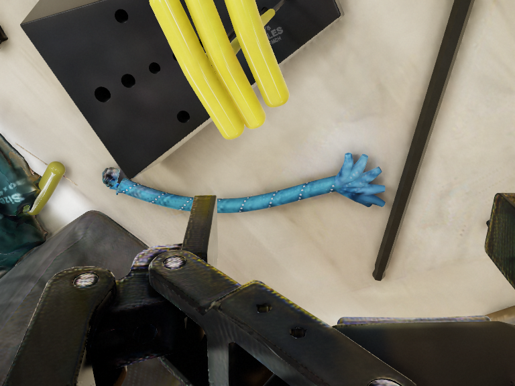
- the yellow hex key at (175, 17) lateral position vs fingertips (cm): left: 6.6
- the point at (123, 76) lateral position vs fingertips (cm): left: 12.0
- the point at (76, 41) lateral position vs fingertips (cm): left: 14.8
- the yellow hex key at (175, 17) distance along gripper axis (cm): 9.2
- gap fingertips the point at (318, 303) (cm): 33.4
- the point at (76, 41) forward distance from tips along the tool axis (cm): 20.1
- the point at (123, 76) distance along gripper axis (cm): 20.3
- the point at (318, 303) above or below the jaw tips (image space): below
